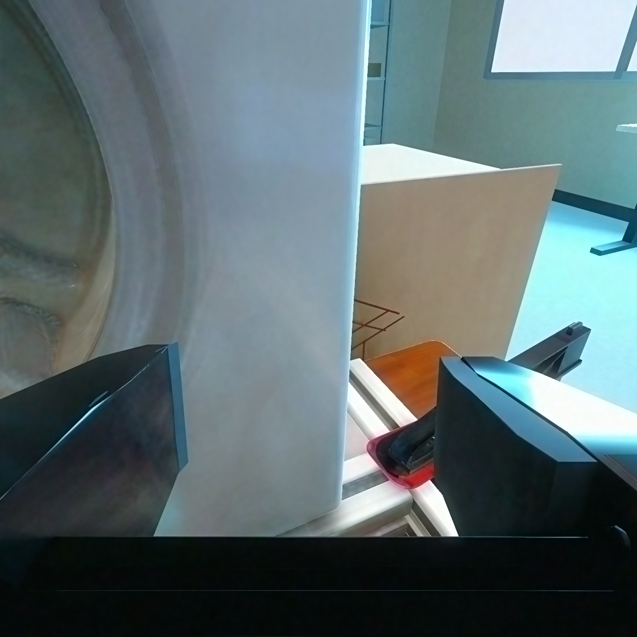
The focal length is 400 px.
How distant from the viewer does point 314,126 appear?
11.5 cm

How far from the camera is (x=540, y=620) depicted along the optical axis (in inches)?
1.29

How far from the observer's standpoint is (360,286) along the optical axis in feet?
1.32

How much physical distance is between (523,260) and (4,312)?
19.68 inches

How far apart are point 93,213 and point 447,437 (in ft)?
0.71

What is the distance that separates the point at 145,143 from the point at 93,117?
1.5 cm

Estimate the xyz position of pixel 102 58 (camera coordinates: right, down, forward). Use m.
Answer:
(-0.059, -0.071, 0.110)

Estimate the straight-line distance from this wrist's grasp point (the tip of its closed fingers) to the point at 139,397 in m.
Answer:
0.03

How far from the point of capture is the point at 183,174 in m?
0.11

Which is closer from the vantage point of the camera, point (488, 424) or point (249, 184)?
point (488, 424)

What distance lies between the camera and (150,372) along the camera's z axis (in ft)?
0.21

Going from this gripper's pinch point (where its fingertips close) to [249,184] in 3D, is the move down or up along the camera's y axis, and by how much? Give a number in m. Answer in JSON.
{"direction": "up", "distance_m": 0.055}

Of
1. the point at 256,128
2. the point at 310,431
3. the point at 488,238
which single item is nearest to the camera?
the point at 256,128

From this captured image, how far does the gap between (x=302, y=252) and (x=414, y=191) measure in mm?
278

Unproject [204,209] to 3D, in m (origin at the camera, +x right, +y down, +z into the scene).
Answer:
(-0.032, -0.031, 0.113)

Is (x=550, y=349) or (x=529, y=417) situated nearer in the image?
(x=529, y=417)

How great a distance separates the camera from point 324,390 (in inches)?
6.61

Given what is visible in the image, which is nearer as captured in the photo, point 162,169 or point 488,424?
point 488,424

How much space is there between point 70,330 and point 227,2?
0.17 m

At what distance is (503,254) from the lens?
0.47 m

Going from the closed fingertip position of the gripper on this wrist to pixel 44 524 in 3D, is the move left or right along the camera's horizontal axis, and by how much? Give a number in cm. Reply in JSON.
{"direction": "left", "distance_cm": 2.5}

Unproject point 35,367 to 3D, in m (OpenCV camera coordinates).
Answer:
(-0.126, 0.022, 0.180)

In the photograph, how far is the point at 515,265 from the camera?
0.49 meters

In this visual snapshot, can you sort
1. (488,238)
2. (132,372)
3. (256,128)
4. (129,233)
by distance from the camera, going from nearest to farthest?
(132,372), (256,128), (129,233), (488,238)

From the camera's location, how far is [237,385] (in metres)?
0.15

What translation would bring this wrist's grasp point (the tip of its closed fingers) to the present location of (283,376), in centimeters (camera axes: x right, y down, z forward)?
(-1.1, 0.6, 7.6)
